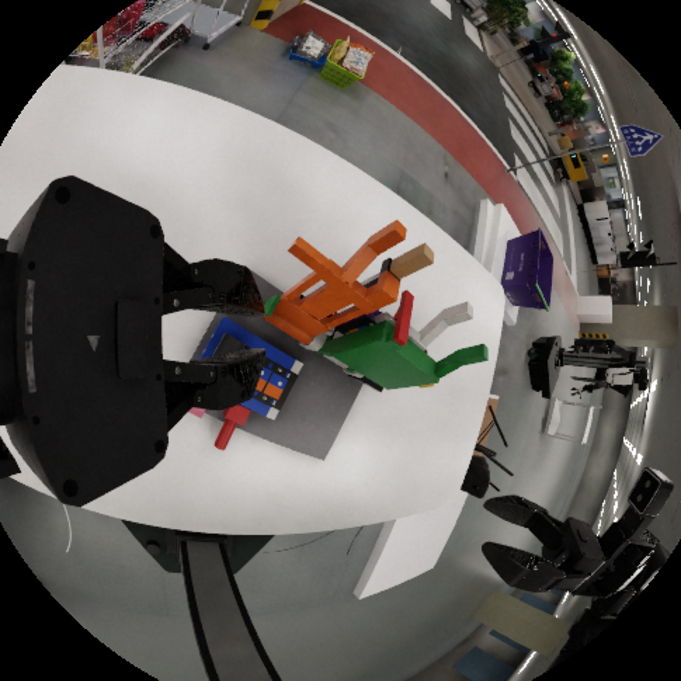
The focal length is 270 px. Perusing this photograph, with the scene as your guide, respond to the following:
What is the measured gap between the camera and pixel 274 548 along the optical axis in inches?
45.38

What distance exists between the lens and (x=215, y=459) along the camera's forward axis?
297 mm

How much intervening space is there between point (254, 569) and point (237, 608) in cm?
96.4

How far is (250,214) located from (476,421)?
0.65 metres

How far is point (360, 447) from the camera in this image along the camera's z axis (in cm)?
41.2

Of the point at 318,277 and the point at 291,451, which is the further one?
the point at 291,451

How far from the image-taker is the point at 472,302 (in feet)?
1.80

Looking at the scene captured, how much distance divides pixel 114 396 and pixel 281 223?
0.32 metres

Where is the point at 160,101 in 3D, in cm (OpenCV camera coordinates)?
(-25.2, -32.7, 20.9)

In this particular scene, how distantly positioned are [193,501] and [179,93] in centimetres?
56.8

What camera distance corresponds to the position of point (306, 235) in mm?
344

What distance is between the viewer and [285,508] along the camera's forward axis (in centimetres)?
35.0

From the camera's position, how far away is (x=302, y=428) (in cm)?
34.5

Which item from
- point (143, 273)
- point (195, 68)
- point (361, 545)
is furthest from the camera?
point (361, 545)

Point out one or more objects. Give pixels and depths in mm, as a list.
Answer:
- green angular plate (382, 346): 241 mm
- green basket (354, 59): 957 mm
- purple crate (527, 284): 1584 mm

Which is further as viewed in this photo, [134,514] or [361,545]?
[361,545]

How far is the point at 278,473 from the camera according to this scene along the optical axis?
34.3cm

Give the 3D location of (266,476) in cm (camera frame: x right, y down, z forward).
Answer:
(-10.3, 18.8, 33.3)
